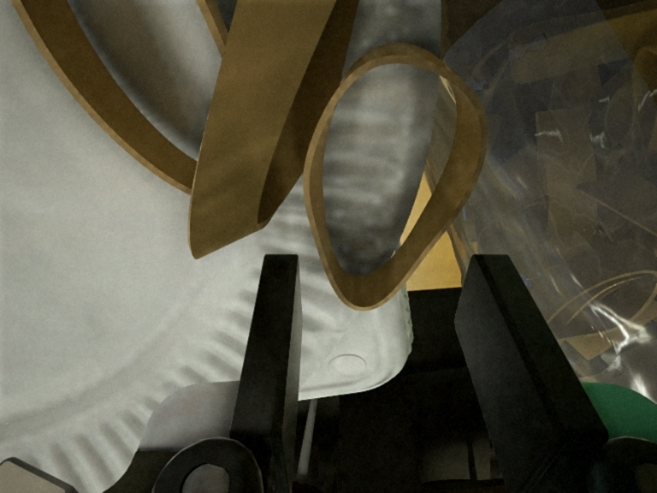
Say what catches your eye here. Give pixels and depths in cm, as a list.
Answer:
- rubber band (52,42): 5.5 cm

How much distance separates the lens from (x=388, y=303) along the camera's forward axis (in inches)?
4.37

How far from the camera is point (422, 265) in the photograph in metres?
0.32

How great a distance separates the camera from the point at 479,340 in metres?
0.08

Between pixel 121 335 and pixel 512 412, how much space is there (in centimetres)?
9.3

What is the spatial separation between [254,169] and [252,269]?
0.04m

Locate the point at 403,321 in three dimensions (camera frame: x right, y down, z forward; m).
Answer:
(0.023, 0.023, 0.121)

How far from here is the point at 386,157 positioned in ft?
0.26

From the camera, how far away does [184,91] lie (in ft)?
0.24

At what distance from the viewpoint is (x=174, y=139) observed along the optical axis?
0.254 ft

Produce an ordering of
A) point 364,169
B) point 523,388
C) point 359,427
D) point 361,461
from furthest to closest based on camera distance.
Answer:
point 359,427 → point 361,461 → point 364,169 → point 523,388

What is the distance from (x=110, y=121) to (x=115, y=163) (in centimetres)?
1.8

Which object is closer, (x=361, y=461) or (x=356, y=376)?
(x=356, y=376)

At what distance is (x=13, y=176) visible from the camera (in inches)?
2.94

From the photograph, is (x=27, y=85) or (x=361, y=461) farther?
(x=361, y=461)

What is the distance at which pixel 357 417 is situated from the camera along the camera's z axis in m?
0.45

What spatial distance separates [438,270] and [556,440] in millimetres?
279

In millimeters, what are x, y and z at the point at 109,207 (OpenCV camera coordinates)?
(-46, -8, 83)
